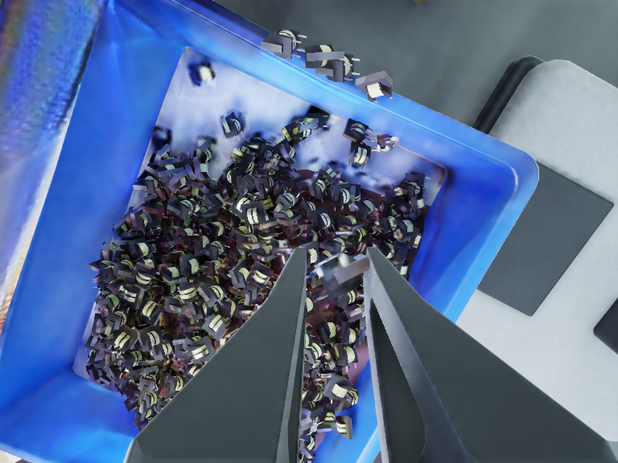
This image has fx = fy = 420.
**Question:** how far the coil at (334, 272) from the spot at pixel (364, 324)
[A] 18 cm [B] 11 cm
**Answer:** [A]

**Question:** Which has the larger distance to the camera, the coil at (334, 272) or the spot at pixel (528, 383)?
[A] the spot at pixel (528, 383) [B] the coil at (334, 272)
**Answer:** [B]

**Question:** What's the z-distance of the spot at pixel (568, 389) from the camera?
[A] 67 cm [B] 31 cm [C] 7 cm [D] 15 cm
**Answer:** [A]

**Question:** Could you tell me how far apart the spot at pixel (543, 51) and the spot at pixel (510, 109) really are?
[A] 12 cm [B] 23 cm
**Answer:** [B]

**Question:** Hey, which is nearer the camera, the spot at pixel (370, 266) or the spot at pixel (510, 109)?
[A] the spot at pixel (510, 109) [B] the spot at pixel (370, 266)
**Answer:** [B]

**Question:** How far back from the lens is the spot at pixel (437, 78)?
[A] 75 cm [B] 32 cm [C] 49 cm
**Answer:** [A]

